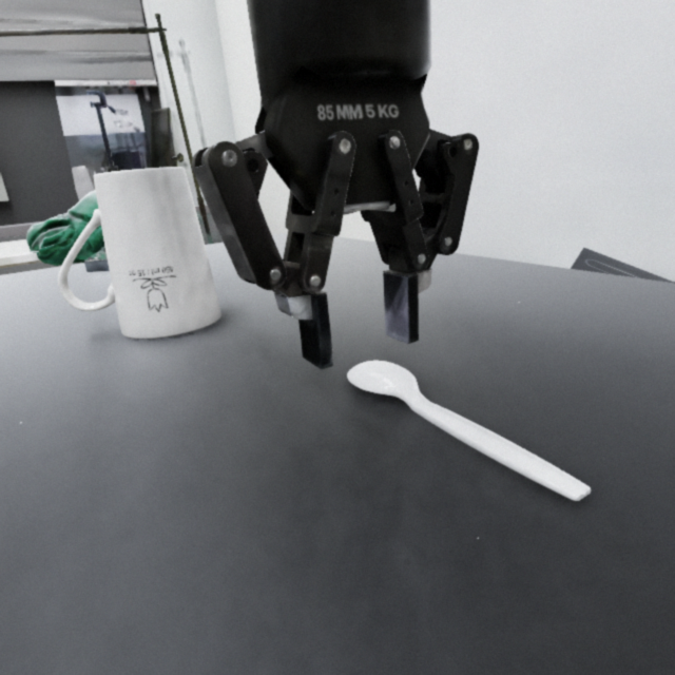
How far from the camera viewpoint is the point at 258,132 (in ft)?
0.631

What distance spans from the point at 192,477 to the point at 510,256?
1034 millimetres

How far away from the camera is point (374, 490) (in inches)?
6.72

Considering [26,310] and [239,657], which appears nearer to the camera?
[239,657]

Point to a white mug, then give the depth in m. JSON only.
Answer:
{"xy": [136, 250], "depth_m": 0.351}

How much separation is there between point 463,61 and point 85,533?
4.007 ft

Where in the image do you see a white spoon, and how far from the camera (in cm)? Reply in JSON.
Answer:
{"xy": [486, 443], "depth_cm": 19.1}

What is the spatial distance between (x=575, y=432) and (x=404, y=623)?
11.6 centimetres

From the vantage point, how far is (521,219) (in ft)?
3.371

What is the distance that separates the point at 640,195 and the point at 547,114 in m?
0.255

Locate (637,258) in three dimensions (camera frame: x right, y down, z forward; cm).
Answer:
(53.1, -13.9, 81.6)

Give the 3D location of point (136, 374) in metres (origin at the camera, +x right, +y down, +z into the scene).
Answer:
(-0.132, 0.025, 0.303)

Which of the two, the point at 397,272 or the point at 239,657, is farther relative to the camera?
the point at 397,272

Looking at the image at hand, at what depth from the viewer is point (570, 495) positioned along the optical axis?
15.6 cm

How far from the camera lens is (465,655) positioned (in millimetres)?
111

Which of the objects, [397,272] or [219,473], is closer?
[219,473]

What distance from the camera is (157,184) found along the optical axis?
0.345 meters

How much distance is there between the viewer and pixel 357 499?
167 millimetres

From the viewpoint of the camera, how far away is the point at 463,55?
42.24 inches
